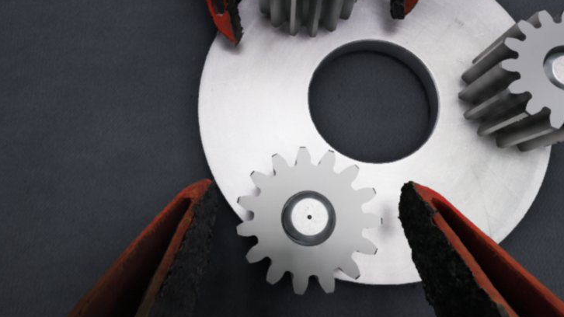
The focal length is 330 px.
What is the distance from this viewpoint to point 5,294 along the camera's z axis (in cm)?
12.0

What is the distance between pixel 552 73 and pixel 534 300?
76mm

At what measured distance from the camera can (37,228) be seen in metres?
0.125

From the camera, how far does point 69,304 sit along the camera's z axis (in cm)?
12.0

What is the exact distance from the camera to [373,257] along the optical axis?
115mm

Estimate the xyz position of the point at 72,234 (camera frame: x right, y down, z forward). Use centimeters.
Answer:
(-8.1, 2.9, 12.5)

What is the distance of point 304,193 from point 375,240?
0.039m

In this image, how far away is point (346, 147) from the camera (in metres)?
0.132

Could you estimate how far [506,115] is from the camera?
109 mm

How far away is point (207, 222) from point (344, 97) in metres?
0.079

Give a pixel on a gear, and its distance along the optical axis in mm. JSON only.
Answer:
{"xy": [322, 256], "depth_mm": 91}

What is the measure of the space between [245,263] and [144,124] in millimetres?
70

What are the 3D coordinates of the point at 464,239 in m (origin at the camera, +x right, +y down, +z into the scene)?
(0.045, 0.020, 0.081)

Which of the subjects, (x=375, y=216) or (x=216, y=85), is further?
(x=216, y=85)

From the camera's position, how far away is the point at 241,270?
0.122 meters

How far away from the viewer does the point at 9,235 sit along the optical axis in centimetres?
12.5

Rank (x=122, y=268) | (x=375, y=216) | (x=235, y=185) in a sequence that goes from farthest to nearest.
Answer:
(x=235, y=185) > (x=375, y=216) > (x=122, y=268)

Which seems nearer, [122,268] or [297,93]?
[122,268]
